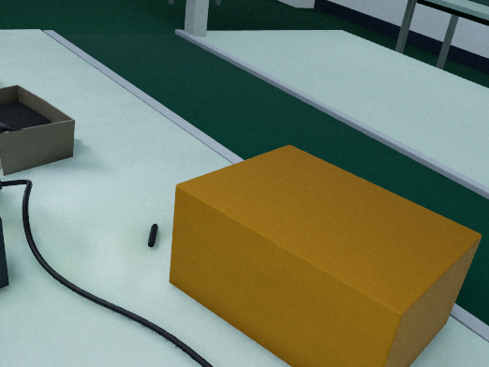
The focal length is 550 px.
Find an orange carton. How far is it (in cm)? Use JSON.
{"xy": [392, 290], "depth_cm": 40.7}
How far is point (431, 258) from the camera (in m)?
0.456
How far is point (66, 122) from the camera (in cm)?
68.7
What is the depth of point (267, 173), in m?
0.535
